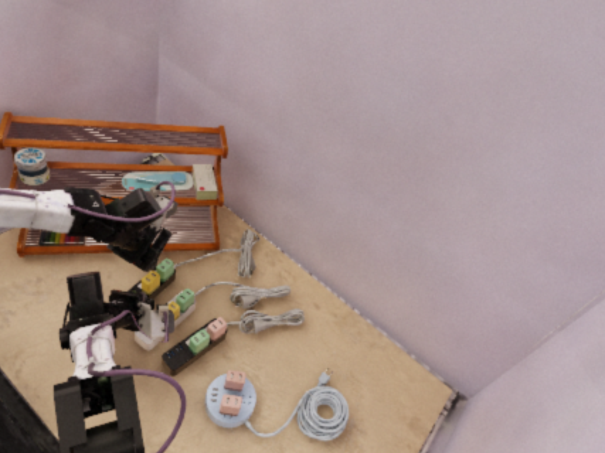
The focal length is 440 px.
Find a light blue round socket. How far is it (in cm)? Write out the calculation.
Pixel: (217, 394)
Edge pixels: (205, 397), (254, 405)
Size in pixels = √((254 − 205)² + (405 − 397)²) = 50 px
True size ≈ 10.8 cm
Distance from the camera = focal length × true size ÷ size in pixels = 440 × 10.8 ÷ 50 = 95.0 cm
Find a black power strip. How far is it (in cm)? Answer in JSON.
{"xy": [172, 360], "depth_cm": 97.9}
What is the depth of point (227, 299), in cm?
115.3
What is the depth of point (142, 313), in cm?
87.7
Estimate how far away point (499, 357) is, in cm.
101.2
